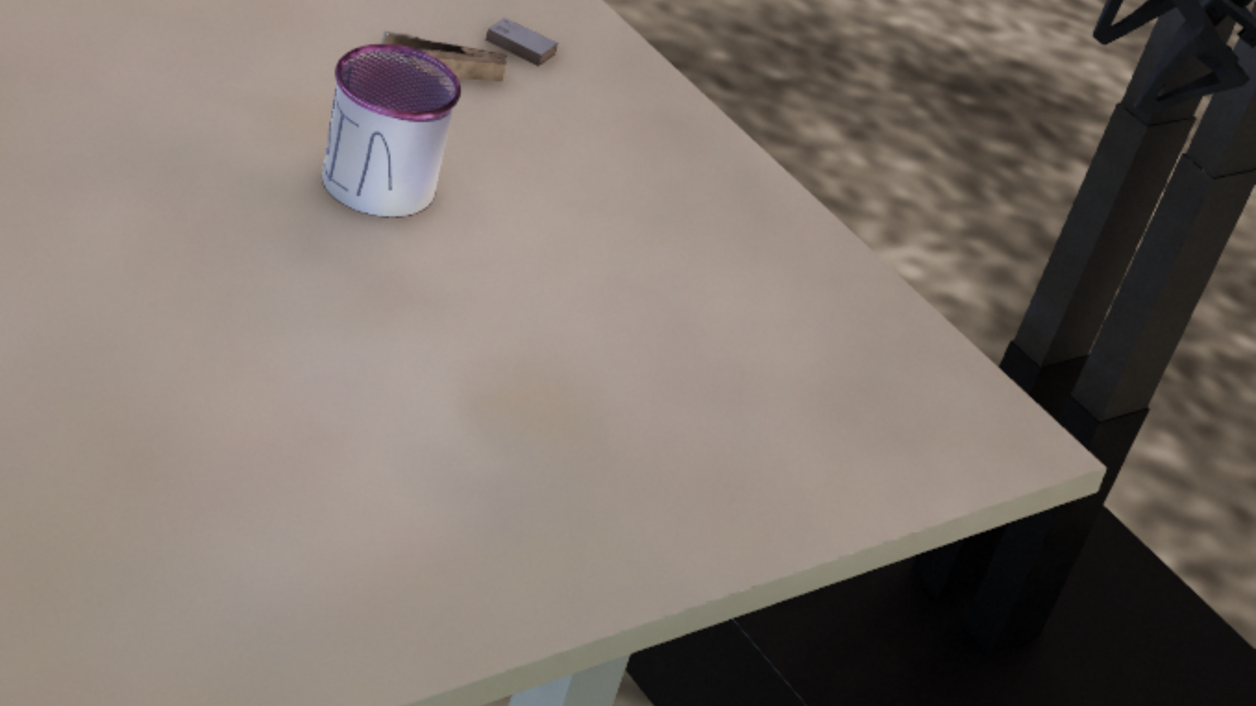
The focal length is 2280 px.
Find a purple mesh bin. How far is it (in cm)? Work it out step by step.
Pixel: (376, 108)
Endpoints: (380, 215), (402, 46)
Size in the image = √((402 - 380)² + (215 - 46)²) = 170 px
Real size ≈ 12.5 cm
Distance from the camera = focal length · real size / size in the image = 2280 · 12.5 / 170 = 167.6 cm
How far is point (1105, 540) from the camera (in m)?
2.83
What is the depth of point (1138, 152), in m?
2.33
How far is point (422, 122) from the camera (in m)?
1.60
